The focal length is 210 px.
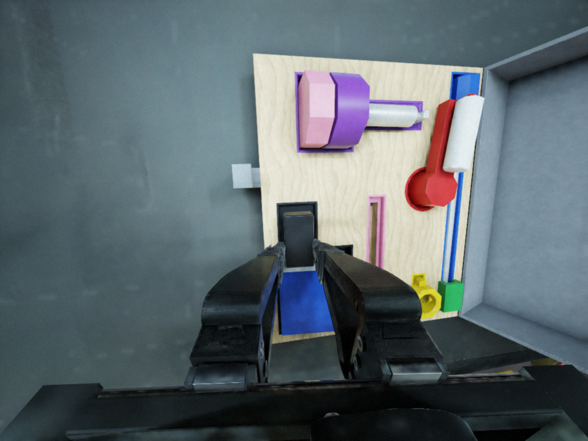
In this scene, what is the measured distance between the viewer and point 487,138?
173 mm

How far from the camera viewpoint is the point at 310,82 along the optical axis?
116 millimetres

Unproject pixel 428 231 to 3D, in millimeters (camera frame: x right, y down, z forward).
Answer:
(114, 9, 176)

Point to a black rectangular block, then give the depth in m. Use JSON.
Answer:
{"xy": [300, 250], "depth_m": 0.142}

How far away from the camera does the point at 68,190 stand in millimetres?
149

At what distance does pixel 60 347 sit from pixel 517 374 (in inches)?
10.90

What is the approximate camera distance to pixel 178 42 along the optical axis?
146 millimetres

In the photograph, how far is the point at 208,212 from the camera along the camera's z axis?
0.167 metres

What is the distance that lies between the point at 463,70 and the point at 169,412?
252 mm

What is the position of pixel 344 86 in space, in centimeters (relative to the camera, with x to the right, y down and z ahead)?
(2.9, -7.6, 11.8)

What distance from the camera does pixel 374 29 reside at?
6.51 inches

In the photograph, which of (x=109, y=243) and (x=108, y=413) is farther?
(x=109, y=243)

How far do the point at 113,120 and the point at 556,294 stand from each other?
1.196ft

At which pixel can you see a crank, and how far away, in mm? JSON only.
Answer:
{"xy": [455, 137], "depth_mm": 141}

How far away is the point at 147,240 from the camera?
0.534 ft

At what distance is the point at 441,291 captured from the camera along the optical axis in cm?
18.3

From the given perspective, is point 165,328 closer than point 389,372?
No

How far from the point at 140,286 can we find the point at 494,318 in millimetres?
305

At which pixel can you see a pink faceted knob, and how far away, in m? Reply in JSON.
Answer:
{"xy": [316, 107], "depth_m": 0.118}

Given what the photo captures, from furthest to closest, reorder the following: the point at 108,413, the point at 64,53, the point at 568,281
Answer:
the point at 568,281, the point at 64,53, the point at 108,413
